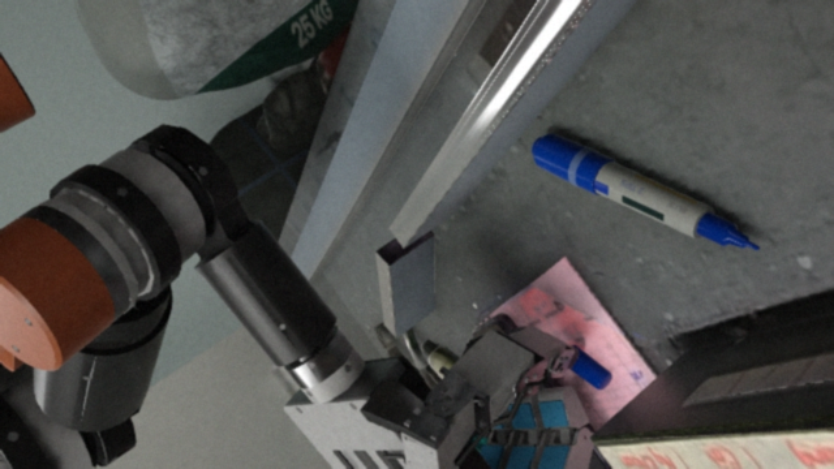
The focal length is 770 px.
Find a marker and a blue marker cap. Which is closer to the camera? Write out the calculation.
Marker: pixel (550, 156), depth ≈ 40.9 cm
Blue marker cap: pixel (585, 361), depth ≈ 52.6 cm
Depths: 40.9 < 52.6
Closer to the camera: marker
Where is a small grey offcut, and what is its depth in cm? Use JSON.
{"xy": [404, 287], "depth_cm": 66.7}
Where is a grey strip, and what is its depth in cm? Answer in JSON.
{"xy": [546, 55], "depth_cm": 31.5}
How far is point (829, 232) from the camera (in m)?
0.313
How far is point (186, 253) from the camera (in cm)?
41.4
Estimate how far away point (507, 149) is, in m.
0.466
